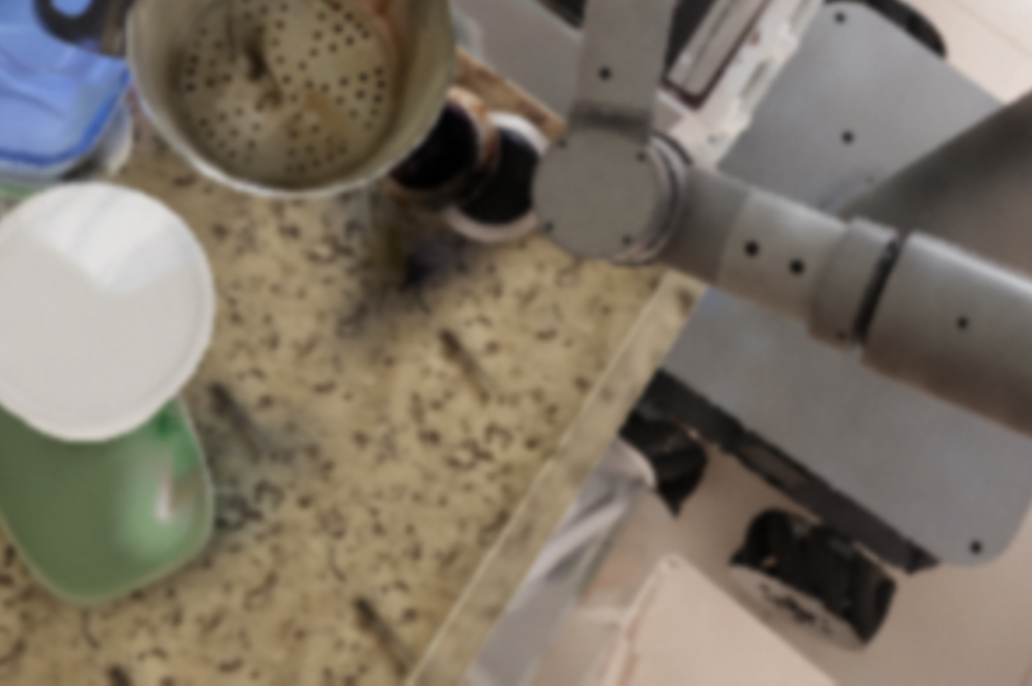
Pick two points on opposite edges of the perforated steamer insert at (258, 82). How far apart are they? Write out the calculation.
Physical size ~ 13.2 cm
Edges: (171, 82), (394, 82)
Size in the image = 394 - 171 = 223 px
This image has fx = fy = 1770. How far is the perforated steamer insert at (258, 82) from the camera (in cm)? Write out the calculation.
Depth = focal length * physical size / size in the image = 1770 * 13.2 / 223 = 104.8 cm
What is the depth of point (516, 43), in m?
1.39
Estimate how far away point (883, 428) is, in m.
1.89
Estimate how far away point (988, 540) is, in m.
1.88
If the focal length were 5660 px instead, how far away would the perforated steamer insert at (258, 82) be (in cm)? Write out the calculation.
Depth = focal length * physical size / size in the image = 5660 * 13.2 / 223 = 335.0 cm
